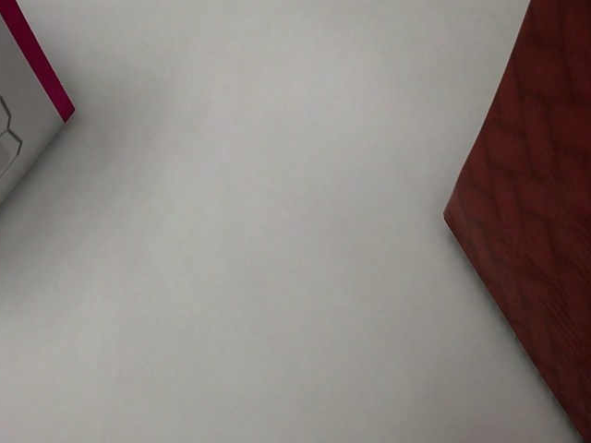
Say whether the spot at pixel [362, 121] is located less than 500 mm from the camera that shot this.
yes
How far does the camera sit from the spot at pixel [366, 69] (mm)? Digits only.
249
How far into the scene is the spot at pixel [104, 89], counting from the camera (mm)? Digits only.
247
How far from the spot at pixel [560, 371] is the spot at pixel [104, 89] (mm)? Digits only.
164
Camera distance of the spot at pixel [186, 79] (mm)? Digits only.
248
In this picture, how far from the camera is the spot at pixel [560, 371] (mm)? Digits only.
190
Looking at this photo, what's the depth of the spot at pixel [525, 57] (mm)? Digits only.
146
